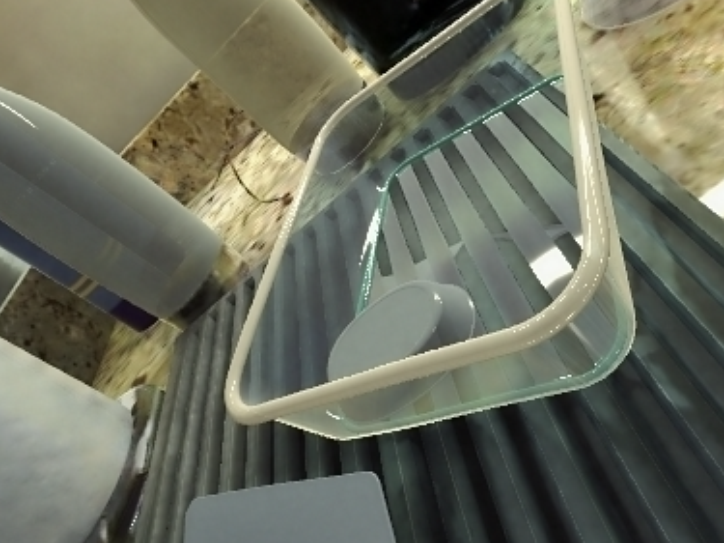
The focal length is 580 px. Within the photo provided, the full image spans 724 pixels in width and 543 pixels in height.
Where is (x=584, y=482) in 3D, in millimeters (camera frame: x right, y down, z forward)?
(61, 57, 171)

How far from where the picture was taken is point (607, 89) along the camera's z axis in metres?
0.286

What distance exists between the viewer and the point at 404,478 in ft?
0.709

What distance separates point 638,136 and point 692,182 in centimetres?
4.2

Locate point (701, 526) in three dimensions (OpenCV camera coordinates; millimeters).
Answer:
(80, 59, 147)

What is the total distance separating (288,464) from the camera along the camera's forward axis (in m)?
0.266

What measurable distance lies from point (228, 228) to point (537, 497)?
1.463 feet

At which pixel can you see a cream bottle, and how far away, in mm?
(300, 80), 408 mm

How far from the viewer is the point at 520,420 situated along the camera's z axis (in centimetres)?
20.2

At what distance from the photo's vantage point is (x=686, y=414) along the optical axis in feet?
0.529

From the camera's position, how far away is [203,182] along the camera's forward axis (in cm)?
74.1

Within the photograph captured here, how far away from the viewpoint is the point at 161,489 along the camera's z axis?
0.329 metres

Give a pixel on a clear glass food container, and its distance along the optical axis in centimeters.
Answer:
(319, 250), 29.8 centimeters

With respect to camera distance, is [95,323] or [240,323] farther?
[95,323]

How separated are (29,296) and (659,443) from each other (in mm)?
592

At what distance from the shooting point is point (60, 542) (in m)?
0.347

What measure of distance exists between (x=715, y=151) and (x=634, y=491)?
133 millimetres
